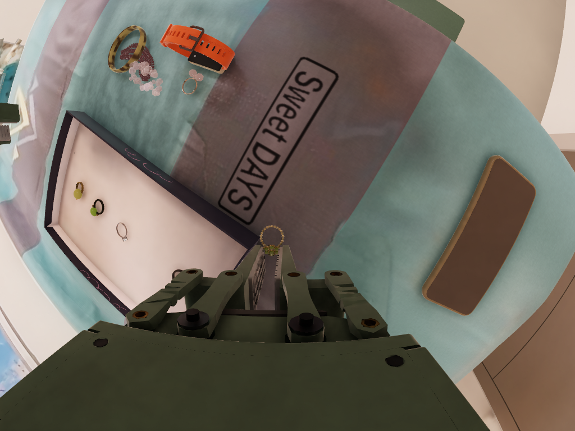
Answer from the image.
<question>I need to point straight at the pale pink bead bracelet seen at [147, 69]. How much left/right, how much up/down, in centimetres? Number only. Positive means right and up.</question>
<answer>[-14.0, 18.9]</answer>
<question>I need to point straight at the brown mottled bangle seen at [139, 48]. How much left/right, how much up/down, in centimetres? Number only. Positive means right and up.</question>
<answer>[-15.5, 21.9]</answer>
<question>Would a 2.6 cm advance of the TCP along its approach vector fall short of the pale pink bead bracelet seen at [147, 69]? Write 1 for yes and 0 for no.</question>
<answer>1</answer>
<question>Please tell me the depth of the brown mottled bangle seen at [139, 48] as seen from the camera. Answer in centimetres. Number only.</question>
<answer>21.0</answer>
